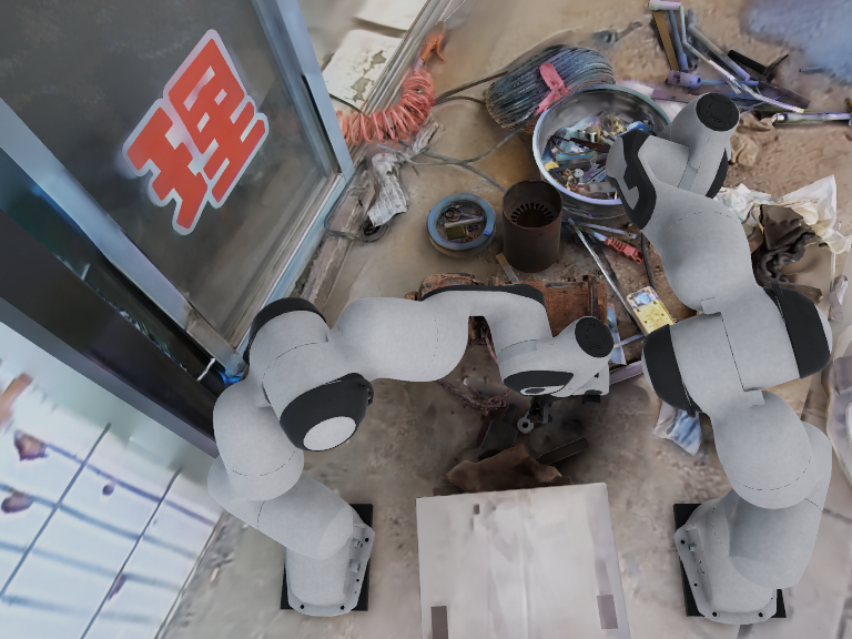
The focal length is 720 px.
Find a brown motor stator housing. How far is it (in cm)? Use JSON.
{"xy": [529, 210], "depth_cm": 162.4}
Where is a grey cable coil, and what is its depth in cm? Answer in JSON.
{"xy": [527, 82], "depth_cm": 168.7}
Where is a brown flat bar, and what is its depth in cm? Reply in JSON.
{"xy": [663, 36], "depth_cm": 193.7}
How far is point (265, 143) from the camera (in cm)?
158.2
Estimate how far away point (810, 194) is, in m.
1.520
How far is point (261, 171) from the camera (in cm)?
160.4
